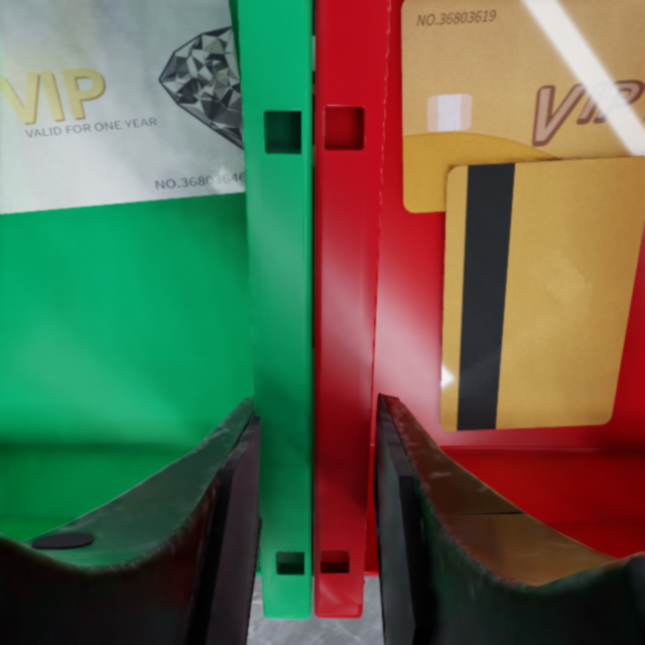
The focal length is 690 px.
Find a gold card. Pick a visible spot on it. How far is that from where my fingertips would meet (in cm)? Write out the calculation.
Where the fingertips would meet: at (316, 389), depth ≈ 14.2 cm
Gold card: at (512, 282), depth ≈ 19.7 cm
Forward = object depth - fingertip depth = 19.7 - 14.2 = 5.5 cm
Right of the fingertips ≈ 5.5 cm
Down from the fingertips ≈ -2.5 cm
Total distance = √(forward² + right² + down²) = √(5.5² + 5.5² + (-2.5)²) = 8.2 cm
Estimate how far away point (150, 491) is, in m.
0.09
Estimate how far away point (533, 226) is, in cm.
18.9
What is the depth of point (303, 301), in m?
0.12
